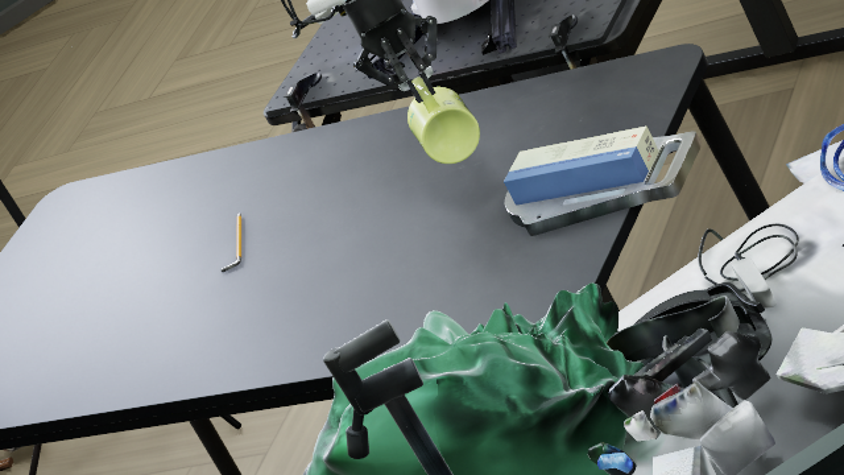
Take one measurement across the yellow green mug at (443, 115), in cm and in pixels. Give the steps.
Actual size ≈ 8.4 cm
Opposite edges: (415, 135), (464, 102)
Apparent size = √((464 − 415)² + (135 − 102)²) = 59 px
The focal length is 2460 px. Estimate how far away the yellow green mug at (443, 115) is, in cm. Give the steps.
Distance from the camera = focal length × actual size / apparent size = 2460 × 8.4 / 59 = 350.2 cm
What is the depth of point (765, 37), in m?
5.051
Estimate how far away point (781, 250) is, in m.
3.117
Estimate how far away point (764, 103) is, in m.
5.012
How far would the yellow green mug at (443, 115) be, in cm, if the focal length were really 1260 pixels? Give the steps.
Distance from the camera = focal length × actual size / apparent size = 1260 × 8.4 / 59 = 179.4 cm
